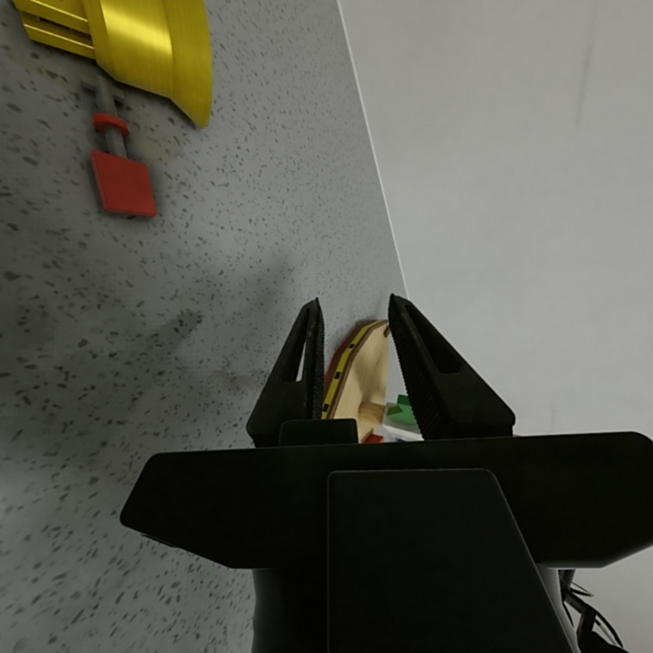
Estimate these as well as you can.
**If we only count the gripper's forward direction, how far is pixel x=178, y=102 from the fingertips?
A: 1.9 inches
B: 2.8 inches**
B

**How far do I shift left or right to line up with the key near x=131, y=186?
A: 4.3 inches to the right
B: 4.3 inches to the left**
B

**How far past the fingertips, in the pointing direction, is the key?
A: 1.3 inches
B: 3.8 inches
C: 6.3 inches
D: 2.2 inches**
A

**How far past the fingertips, in the pointing direction, is pixel x=34, y=27?
A: 1.9 inches
B: 1.2 inches**
A

**How far forward until the jaws are level with pixel x=233, y=175?
A: 7.1 inches
B: 3.9 inches**
B

**Which way is pixel x=233, y=175 from the fingertips, left or right, and how far?
A: 3.2 inches to the right
B: 3.2 inches to the left**
B

**Find the left/right offset of pixel x=34, y=27 relative to the tips of the gripper.
A: 5.0 inches to the left
B: 5.0 inches to the right**
A

